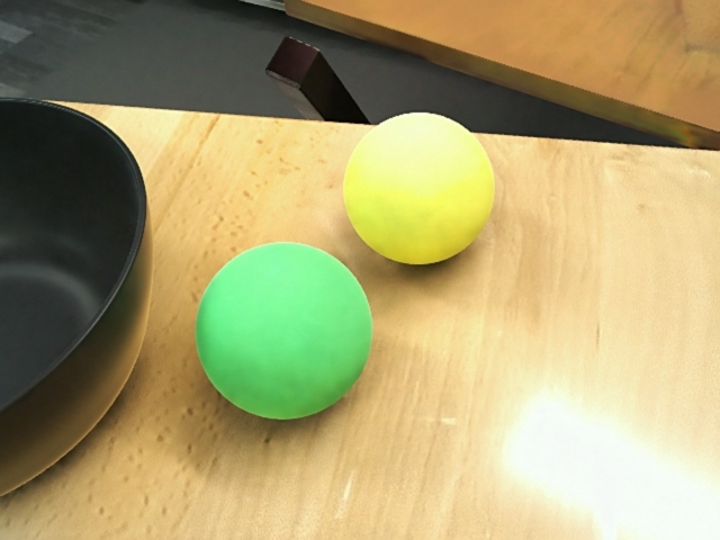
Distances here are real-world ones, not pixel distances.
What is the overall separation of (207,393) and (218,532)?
5.4cm

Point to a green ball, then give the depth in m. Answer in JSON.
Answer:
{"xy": [264, 344], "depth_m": 0.229}

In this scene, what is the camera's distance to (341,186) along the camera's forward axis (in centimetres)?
34.7

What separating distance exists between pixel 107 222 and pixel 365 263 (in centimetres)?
10.7

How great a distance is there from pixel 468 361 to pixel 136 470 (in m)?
0.12

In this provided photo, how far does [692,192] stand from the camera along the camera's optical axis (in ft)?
1.06

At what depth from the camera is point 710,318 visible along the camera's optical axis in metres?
0.28

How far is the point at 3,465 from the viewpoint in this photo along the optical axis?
221 mm

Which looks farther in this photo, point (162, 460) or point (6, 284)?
point (6, 284)

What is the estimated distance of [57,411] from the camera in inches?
8.76

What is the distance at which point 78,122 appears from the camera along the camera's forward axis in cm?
29.1

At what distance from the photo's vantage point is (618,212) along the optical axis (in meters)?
0.32

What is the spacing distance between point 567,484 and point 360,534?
6.9 cm

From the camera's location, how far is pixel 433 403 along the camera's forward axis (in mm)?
268

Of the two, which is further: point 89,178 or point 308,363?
point 89,178

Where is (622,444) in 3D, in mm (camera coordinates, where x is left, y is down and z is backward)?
(-87, 58, -251)

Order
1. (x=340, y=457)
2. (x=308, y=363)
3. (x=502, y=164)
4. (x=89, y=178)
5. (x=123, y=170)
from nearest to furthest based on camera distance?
(x=308, y=363)
(x=340, y=457)
(x=123, y=170)
(x=89, y=178)
(x=502, y=164)

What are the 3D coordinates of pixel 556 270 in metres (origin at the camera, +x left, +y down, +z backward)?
(-0.079, 0.000, -0.302)

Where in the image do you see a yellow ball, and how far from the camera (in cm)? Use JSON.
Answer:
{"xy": [402, 208], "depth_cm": 27.2}
